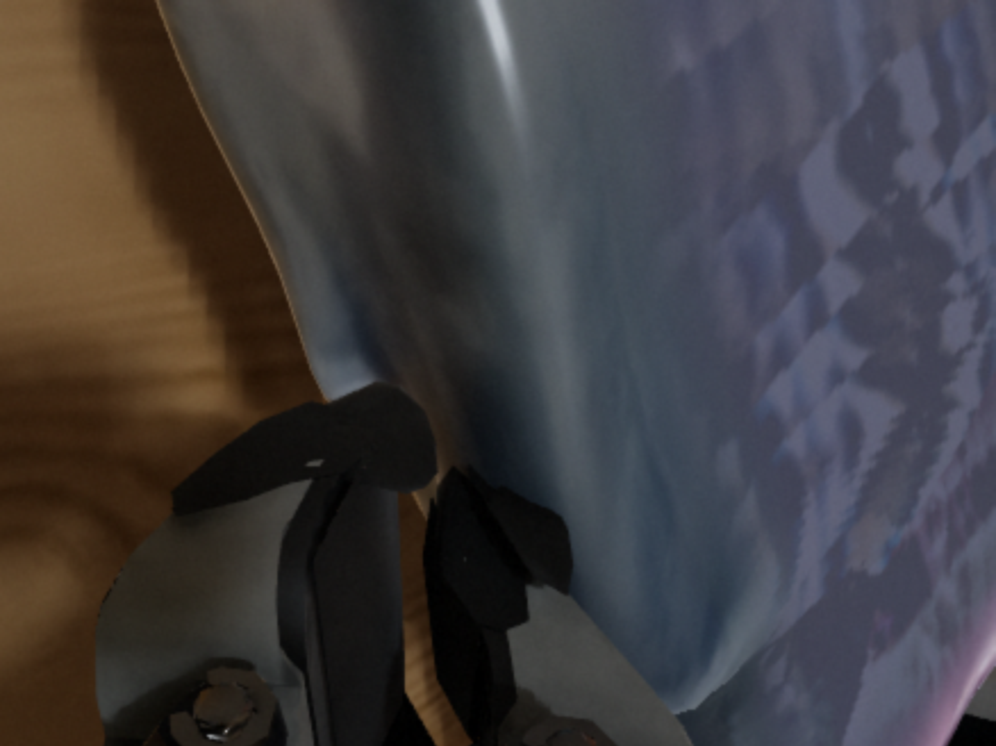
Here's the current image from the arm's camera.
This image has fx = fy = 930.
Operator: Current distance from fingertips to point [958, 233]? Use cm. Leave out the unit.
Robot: 10.4
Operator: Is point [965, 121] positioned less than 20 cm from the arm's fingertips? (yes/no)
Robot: Yes
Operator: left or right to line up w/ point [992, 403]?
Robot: right
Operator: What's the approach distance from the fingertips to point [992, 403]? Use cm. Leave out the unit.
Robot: 4.6
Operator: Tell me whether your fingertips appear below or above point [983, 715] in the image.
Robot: Above
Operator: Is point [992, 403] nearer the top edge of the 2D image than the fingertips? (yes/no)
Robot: Yes
